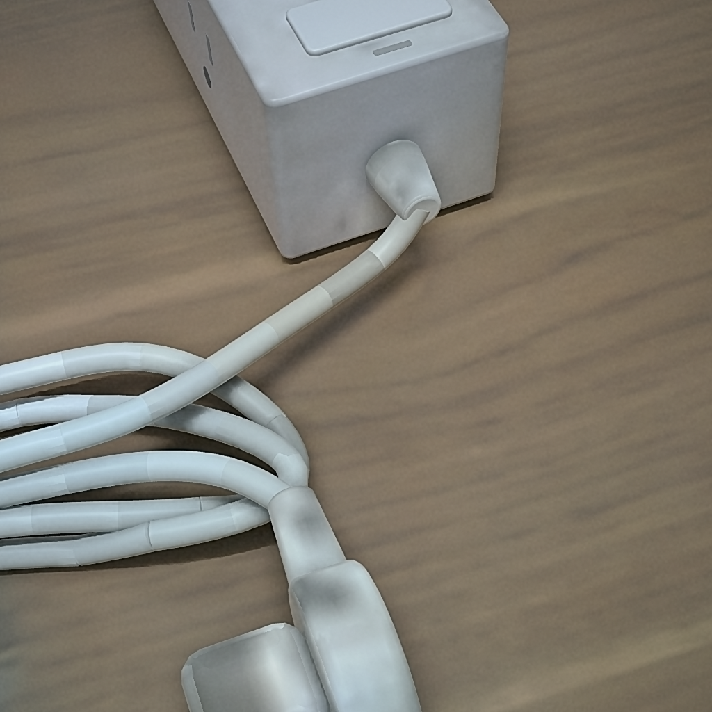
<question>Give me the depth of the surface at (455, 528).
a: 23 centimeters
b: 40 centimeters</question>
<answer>a</answer>
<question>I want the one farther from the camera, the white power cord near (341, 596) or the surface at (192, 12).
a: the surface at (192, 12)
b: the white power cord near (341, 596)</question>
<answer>a</answer>
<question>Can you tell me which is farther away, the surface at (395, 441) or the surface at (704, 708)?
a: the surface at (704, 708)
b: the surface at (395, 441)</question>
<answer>b</answer>
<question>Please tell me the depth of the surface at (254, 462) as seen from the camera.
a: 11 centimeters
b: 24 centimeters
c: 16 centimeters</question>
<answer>b</answer>
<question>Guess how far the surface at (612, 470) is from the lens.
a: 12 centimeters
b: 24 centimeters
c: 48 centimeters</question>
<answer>b</answer>
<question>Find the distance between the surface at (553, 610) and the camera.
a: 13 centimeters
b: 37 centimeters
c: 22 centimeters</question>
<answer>c</answer>
